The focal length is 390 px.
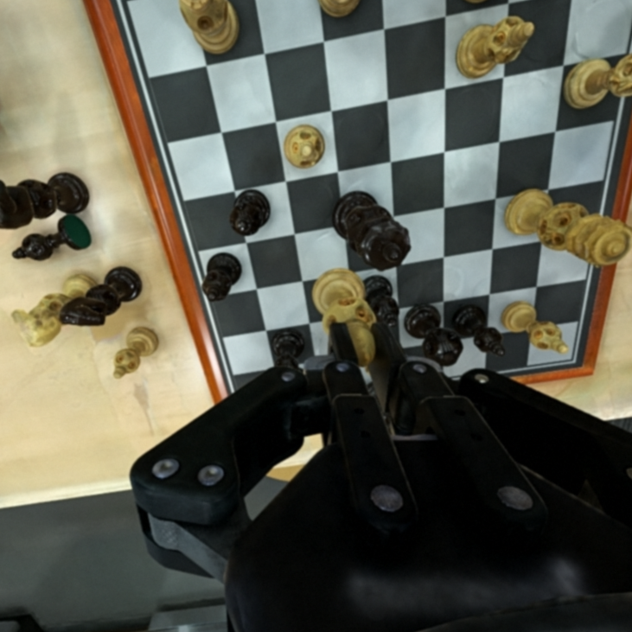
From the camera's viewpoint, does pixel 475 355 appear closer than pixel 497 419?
No

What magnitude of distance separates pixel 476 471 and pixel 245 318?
28.1 centimetres

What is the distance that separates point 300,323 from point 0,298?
0.275m

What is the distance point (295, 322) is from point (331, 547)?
0.283m

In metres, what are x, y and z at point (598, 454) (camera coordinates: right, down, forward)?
(0.067, 0.034, 0.095)

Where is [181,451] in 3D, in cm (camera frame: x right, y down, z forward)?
(-3.1, 3.1, 8.5)

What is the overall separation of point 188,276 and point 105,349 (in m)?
0.128

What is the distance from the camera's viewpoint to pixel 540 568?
6.9 cm

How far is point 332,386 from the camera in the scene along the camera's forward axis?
0.115 meters

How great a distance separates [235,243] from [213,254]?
0.067 feet

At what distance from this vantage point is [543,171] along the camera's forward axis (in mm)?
314

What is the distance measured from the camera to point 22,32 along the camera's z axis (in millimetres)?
272

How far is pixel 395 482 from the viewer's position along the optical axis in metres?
0.075

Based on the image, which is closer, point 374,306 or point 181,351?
point 374,306

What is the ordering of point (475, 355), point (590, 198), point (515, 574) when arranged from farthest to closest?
point (475, 355), point (590, 198), point (515, 574)

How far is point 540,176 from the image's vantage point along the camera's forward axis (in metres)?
0.315

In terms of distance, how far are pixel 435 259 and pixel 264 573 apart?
30.6cm

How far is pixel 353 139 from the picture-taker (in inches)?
11.63

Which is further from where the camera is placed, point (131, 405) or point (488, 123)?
point (131, 405)

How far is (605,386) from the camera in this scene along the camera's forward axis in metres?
0.424

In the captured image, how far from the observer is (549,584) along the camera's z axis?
0.066m

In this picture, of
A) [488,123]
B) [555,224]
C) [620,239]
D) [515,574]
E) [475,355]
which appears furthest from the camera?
[475,355]

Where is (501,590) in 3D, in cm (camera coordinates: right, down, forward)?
(3.1, 4.7, 6.4)
